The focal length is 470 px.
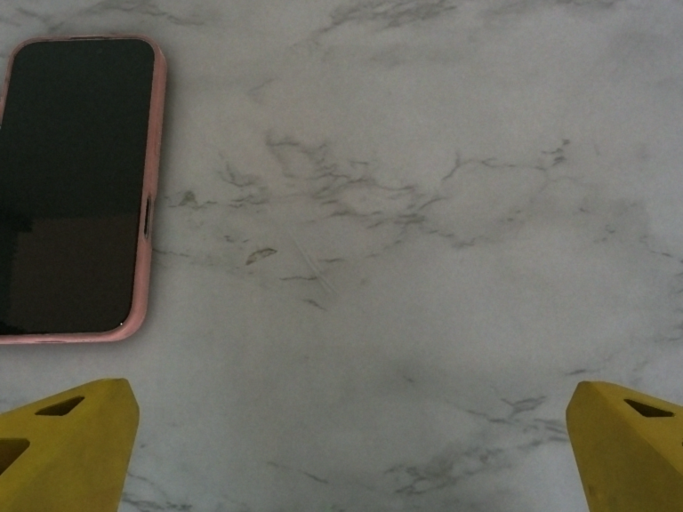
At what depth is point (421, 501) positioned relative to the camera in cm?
18.7

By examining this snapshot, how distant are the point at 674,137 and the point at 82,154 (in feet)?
0.929

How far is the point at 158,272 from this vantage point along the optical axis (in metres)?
0.214

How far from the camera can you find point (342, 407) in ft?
0.646

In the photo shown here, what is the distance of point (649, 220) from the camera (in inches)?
8.65

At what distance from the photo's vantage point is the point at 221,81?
24.2 centimetres

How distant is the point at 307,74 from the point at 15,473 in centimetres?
21.7

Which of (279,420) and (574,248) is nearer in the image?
(279,420)

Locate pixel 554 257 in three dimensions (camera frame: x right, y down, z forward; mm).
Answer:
(97, 1, 215)

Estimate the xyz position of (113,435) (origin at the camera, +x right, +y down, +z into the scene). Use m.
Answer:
(-0.044, 0.035, 0.092)

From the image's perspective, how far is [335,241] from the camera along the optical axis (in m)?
0.217

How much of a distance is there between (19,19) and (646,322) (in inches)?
13.65

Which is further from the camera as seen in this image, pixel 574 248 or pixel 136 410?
pixel 574 248

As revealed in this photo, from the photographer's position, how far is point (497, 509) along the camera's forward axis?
18.6cm

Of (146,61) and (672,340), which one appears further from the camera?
(146,61)

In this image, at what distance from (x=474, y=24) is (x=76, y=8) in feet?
0.703

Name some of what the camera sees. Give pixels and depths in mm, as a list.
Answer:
- pink phone case (139, 288): 201 mm

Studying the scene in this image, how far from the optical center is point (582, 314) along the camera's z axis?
8.17 inches
